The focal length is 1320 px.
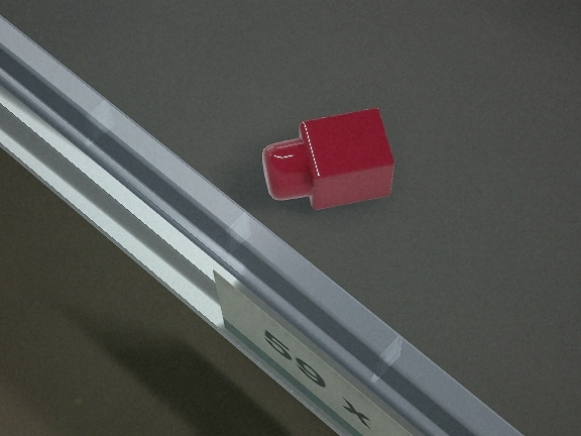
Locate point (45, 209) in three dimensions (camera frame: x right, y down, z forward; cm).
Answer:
(-11.7, -0.4, 63.3)

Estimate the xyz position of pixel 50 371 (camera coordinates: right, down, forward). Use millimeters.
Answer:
(-108, 69, 596)

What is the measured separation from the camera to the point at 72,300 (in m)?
0.61

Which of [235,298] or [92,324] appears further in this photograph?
[92,324]

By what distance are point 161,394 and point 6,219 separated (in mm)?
118

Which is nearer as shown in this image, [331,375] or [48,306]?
[331,375]

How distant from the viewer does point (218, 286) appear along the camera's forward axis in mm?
531

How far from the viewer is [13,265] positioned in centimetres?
61.9

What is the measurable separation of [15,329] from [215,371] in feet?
0.31

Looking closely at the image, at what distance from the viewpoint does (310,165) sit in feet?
1.98

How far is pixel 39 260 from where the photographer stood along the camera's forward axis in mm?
620

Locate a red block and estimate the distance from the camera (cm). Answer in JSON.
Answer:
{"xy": [325, 167], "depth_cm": 60.1}

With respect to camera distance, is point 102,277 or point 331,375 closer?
point 331,375

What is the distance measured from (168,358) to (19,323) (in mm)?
72

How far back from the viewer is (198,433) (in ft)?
1.91

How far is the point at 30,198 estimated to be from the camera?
63.5cm

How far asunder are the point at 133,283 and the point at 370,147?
0.415ft

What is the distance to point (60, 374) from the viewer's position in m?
0.59
